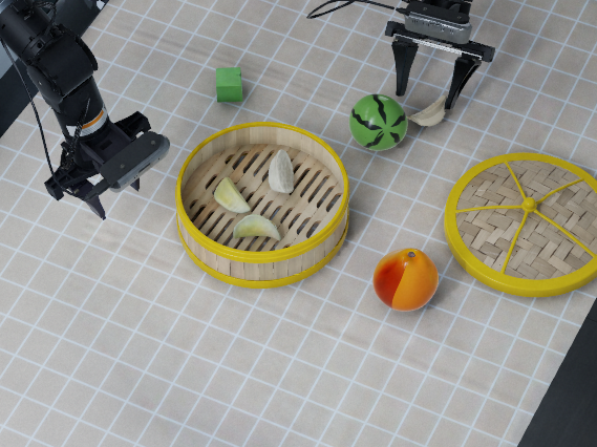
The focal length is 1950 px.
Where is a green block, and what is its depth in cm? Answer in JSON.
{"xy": [229, 93], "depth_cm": 260.1}
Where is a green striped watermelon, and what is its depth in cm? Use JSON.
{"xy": [381, 131], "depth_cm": 249.3}
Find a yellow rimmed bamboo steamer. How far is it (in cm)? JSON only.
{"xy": [204, 163], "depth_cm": 251.6}
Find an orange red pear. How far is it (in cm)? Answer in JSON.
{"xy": [397, 275], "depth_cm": 234.8}
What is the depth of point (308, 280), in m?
2.435
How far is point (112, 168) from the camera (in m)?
2.211
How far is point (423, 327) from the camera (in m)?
2.385
